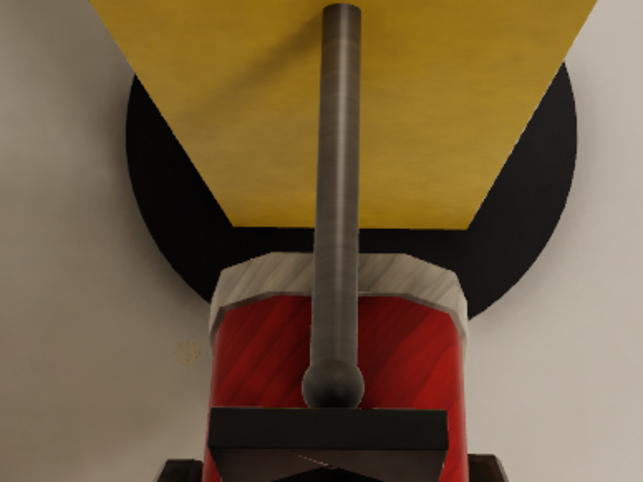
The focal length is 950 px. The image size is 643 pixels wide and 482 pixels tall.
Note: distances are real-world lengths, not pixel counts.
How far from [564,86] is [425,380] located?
0.17 meters

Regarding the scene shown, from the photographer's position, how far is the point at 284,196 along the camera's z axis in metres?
0.23

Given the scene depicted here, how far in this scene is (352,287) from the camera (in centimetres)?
10.4

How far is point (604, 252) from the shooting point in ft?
0.93

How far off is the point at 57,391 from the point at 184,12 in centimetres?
18.4

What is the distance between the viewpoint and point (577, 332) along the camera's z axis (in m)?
0.28

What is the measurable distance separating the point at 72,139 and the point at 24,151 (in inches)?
0.59

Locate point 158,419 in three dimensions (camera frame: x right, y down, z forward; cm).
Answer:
(-4.7, 5.2, 27.9)

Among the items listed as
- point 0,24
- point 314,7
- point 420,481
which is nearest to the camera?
point 420,481

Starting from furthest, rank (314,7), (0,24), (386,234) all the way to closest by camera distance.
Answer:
(0,24) > (386,234) > (314,7)

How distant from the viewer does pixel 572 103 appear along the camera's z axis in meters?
0.27

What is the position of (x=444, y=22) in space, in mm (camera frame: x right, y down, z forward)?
(16, -29, 125)

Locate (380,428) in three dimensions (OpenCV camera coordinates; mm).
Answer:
(5, 17, 87)

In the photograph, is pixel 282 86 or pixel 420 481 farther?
pixel 282 86

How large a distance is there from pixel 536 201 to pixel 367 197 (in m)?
0.07

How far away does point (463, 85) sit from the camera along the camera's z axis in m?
0.15

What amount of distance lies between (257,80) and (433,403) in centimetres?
5.8

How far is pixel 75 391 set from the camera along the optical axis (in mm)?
281

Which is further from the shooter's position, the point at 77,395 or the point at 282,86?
the point at 77,395

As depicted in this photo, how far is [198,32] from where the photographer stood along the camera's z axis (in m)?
0.13

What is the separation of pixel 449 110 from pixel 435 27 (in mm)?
35

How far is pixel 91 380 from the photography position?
28.2 centimetres
